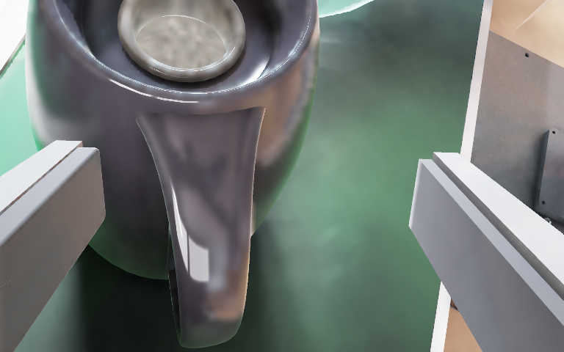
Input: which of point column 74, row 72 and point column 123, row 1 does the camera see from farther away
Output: Point column 123, row 1.
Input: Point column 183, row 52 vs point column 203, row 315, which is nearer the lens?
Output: Point column 203, row 315.
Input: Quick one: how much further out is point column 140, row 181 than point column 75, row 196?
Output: About 8.7 cm.
